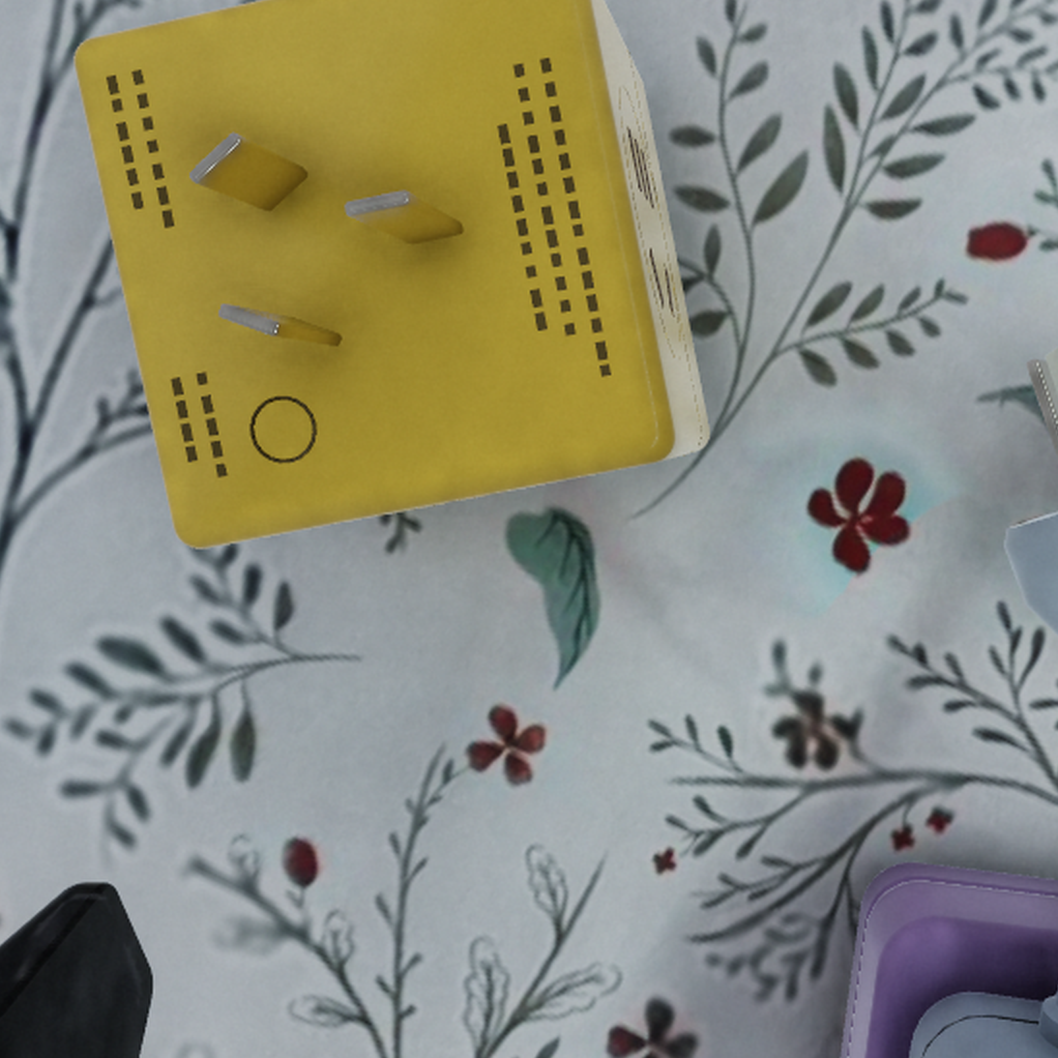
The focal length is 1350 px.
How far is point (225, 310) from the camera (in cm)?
13.2
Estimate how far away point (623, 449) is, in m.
0.149
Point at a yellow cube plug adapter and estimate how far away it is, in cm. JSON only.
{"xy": [447, 277], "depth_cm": 14.9}
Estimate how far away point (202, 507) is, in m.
0.152
